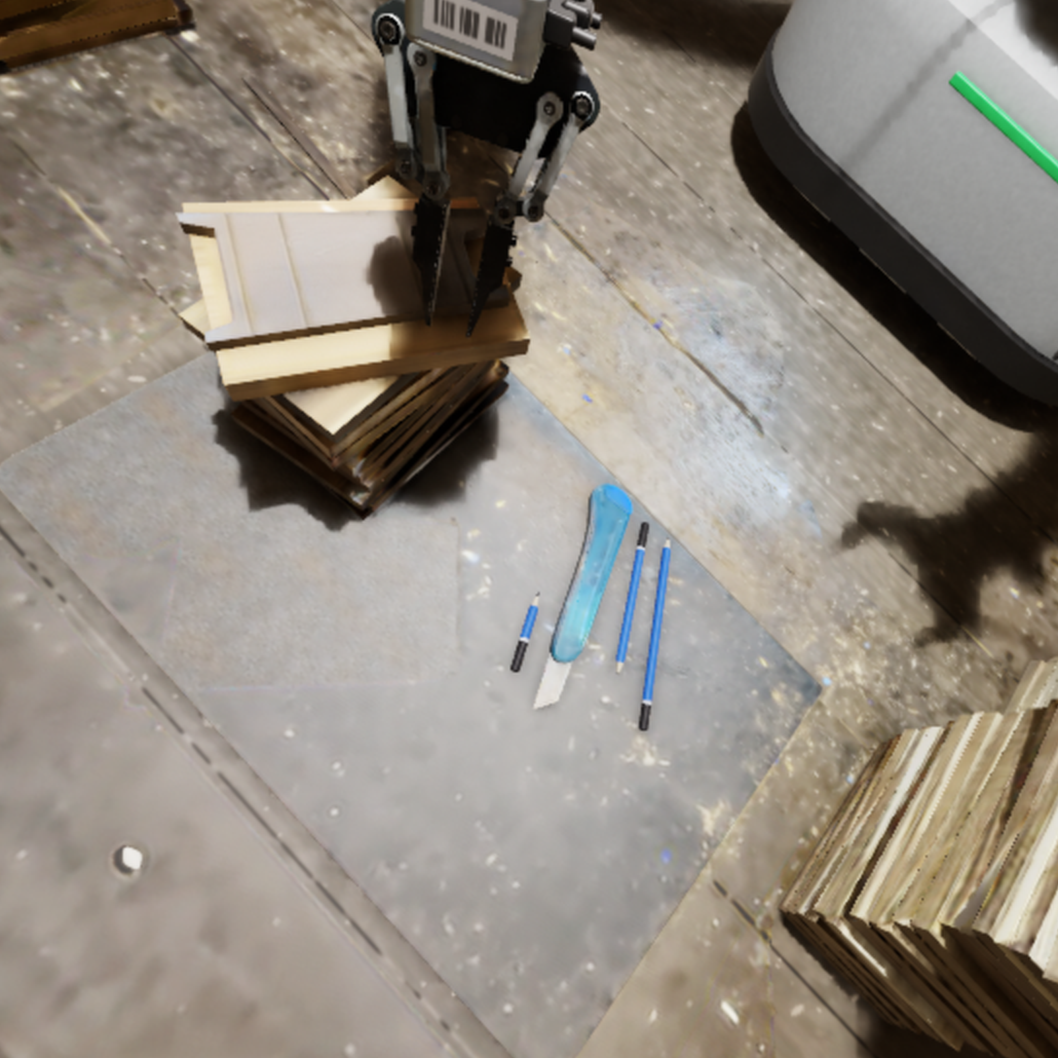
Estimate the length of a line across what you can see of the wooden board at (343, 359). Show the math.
True size: about 17.0 cm
Endpoints: (228, 391), (519, 312)
Size in pixels = sqrt((519 - 228)^2 + (391 - 312)^2) = 302 px
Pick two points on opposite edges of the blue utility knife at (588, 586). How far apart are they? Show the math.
True size: about 17.9 cm
Endpoints: (558, 699), (615, 486)
Size in pixels = sqrt((615 - 558)^2 + (699 - 486)^2) = 220 px
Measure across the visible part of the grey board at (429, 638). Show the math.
True size: about 34.4 cm
Endpoints: (266, 786), (612, 473)
Size in pixels = sqrt((612 - 266)^2 + (786 - 473)^2) = 467 px
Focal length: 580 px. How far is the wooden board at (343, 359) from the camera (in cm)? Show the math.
Distance from the camera = focal length * true size / size in pixels = 580 * 17.0 / 302 = 32.6 cm
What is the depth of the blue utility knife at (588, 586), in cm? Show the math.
Distance from the camera = focal length * true size / size in pixels = 580 * 17.9 / 220 = 47.2 cm
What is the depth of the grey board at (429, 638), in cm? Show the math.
Distance from the camera = focal length * true size / size in pixels = 580 * 34.4 / 467 = 42.7 cm
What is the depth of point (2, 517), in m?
0.409
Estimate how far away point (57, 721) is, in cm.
38.1
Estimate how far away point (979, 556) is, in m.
0.632
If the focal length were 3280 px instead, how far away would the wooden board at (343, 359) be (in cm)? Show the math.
Distance from the camera = focal length * true size / size in pixels = 3280 * 17.0 / 302 = 184.6 cm
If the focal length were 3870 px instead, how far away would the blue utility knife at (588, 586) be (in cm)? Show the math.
Distance from the camera = focal length * true size / size in pixels = 3870 * 17.9 / 220 = 314.9 cm
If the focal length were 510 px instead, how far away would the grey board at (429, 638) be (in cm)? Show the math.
Distance from the camera = focal length * true size / size in pixels = 510 * 34.4 / 467 = 37.6 cm
